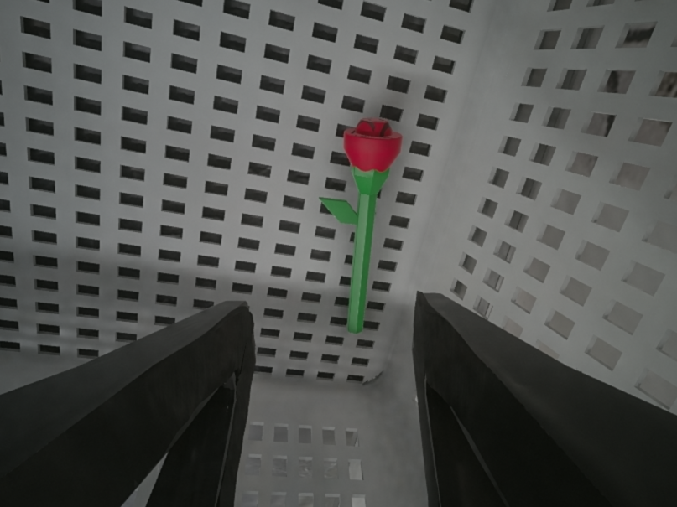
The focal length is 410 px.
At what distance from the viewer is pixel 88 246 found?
15.6 centimetres

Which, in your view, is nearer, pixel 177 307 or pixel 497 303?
pixel 497 303

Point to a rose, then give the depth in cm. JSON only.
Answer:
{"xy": [377, 155], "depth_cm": 12.8}

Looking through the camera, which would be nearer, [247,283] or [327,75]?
[327,75]

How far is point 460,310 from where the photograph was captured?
61mm

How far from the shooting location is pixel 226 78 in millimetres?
141

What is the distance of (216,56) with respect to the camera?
0.135 meters

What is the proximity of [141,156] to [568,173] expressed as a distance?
0.136 metres

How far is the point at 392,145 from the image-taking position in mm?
128

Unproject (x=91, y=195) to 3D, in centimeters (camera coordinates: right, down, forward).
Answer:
(-8.8, -2.1, 15.0)

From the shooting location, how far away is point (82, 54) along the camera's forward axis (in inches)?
5.14

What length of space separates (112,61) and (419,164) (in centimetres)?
10.8

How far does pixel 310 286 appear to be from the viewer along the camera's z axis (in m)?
0.170

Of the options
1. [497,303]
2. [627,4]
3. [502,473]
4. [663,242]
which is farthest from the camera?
[663,242]

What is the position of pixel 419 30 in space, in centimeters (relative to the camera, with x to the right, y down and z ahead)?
(2.8, -7.7, 14.4)

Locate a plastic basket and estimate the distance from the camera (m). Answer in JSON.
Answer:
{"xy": [384, 437], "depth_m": 0.176}

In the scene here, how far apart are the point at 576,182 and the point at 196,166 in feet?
0.397

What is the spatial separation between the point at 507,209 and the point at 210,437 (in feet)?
0.369

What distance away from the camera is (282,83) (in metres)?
0.144
